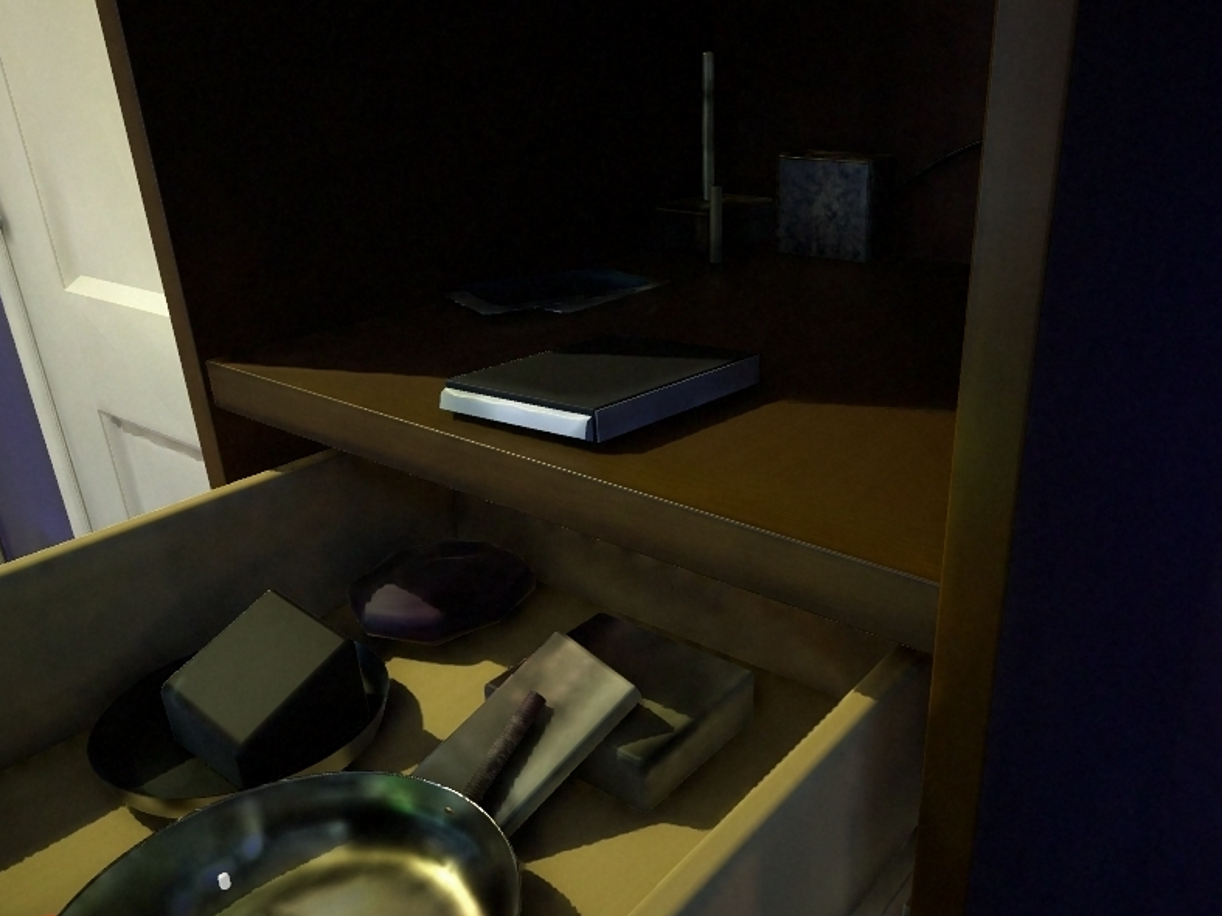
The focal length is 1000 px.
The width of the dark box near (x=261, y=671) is 6.5 cm.
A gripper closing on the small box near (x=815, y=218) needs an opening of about 7.3 cm.
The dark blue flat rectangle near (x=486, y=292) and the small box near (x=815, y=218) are 21.9 cm apart.
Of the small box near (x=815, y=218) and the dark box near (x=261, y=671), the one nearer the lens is the dark box.
